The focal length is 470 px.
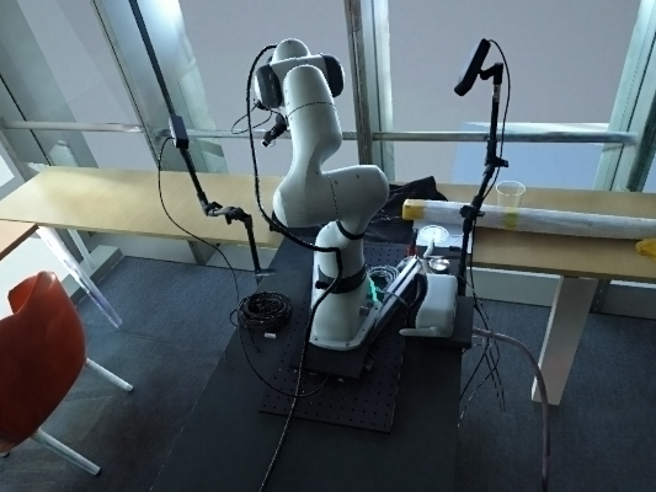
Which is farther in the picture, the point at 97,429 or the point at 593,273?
the point at 97,429

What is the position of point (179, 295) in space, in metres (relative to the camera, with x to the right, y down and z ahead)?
(-0.829, 0.277, 2.611)

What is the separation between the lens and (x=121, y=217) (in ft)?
6.567

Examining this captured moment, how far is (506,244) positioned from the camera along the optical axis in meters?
1.556

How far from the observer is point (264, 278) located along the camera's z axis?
1.444 m

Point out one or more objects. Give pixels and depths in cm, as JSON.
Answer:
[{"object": "coiled black cable", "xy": [261, 327], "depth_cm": 125.9}, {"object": "chair", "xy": [28, 381], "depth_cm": 162.4}, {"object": "white rounded box", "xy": [433, 300], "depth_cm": 114.0}, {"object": "long white tube", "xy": [581, 224], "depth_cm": 150.1}, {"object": "clear plastic cup", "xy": [510, 198], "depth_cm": 158.2}]

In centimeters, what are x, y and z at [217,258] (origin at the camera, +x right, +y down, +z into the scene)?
(-66.2, 7.7, 280.3)

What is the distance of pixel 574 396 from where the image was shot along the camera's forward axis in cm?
185.0

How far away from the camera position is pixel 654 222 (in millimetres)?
1463

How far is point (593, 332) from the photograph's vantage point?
6.786 feet

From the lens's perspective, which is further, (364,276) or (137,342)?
(137,342)

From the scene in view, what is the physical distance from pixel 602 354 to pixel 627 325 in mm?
222

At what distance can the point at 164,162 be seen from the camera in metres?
2.343

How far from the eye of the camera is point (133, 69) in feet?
6.823

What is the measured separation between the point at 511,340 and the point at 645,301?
1387mm

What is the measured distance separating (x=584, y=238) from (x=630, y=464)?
825mm

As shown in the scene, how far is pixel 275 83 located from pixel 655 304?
2031 mm

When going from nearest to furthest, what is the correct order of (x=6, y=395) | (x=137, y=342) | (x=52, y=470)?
(x=6, y=395) < (x=52, y=470) < (x=137, y=342)
